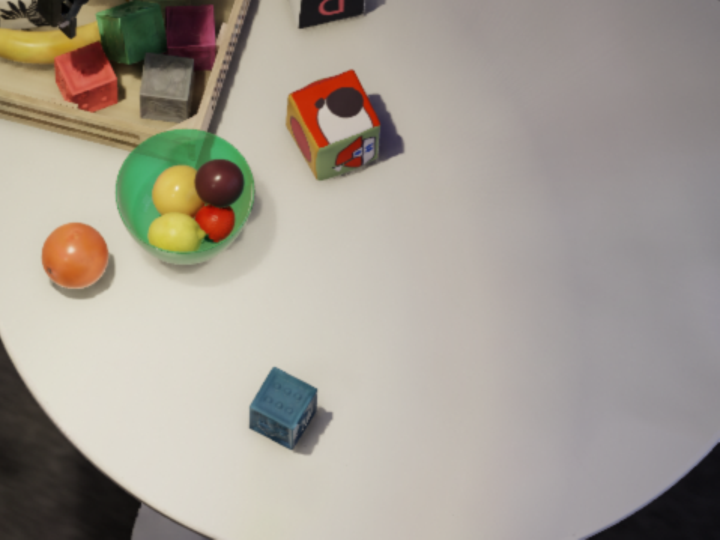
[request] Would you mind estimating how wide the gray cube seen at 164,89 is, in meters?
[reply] ~0.06 m.
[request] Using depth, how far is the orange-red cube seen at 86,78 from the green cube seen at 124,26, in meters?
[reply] ~0.07 m.
